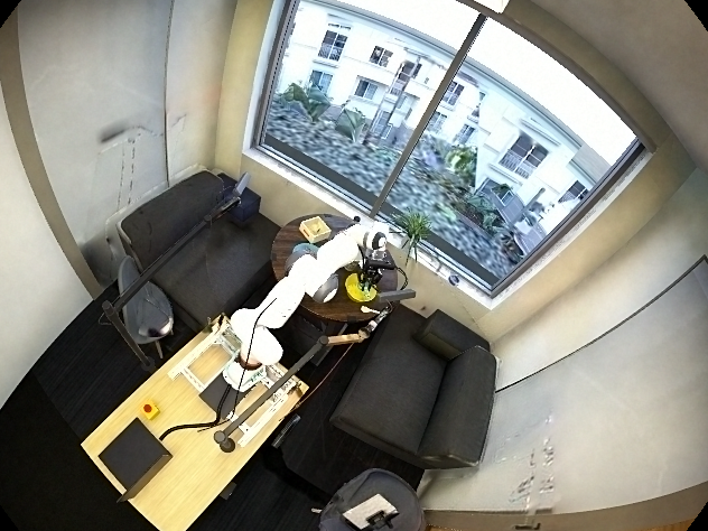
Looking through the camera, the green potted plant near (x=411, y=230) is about 2.16 metres away.
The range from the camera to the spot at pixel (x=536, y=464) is 1.11 metres.
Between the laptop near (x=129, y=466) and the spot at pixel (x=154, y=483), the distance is 0.13 metres.
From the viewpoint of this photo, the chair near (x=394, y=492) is 1.46 metres away.
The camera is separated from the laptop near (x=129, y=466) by 0.78 metres.
